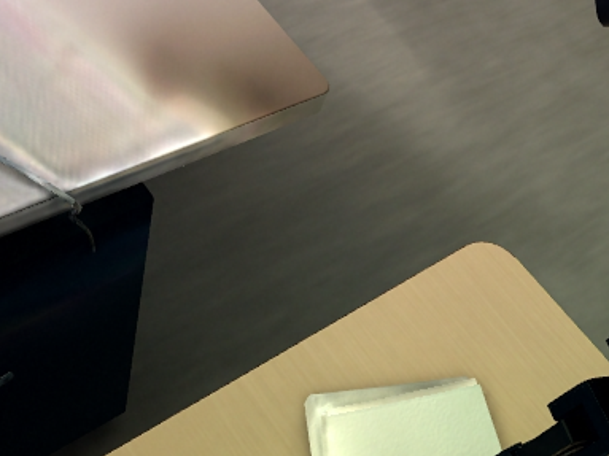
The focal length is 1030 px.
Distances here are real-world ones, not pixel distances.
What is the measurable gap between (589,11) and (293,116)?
5.134ft

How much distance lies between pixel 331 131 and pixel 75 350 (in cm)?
86.1

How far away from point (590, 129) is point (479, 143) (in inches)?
10.40

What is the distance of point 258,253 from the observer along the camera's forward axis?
1845mm

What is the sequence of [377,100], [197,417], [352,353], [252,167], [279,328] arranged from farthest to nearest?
[377,100] > [252,167] > [279,328] > [352,353] > [197,417]

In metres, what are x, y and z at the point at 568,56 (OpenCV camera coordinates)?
(0.584, -0.380, 2.279)

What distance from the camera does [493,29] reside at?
2280 mm

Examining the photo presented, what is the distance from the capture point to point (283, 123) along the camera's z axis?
1.012m

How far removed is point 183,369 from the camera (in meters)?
1.696

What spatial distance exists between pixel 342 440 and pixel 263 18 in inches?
17.34

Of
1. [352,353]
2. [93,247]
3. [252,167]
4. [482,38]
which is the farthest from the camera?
[482,38]

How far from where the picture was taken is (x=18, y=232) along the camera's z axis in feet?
3.538

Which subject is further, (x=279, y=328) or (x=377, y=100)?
(x=377, y=100)

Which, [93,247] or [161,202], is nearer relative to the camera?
[93,247]

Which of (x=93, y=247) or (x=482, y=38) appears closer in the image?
(x=93, y=247)

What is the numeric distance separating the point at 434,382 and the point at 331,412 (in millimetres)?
103

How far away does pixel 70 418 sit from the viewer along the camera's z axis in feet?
4.943

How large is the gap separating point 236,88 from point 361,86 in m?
1.145

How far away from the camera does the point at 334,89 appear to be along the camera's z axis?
2.092 m

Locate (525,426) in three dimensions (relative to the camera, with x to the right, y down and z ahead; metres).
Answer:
(0.198, 0.178, 0.925)

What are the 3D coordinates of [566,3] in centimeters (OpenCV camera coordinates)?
(60.5, -51.7, 237.3)

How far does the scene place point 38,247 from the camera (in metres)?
1.074

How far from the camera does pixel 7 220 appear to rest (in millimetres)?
874
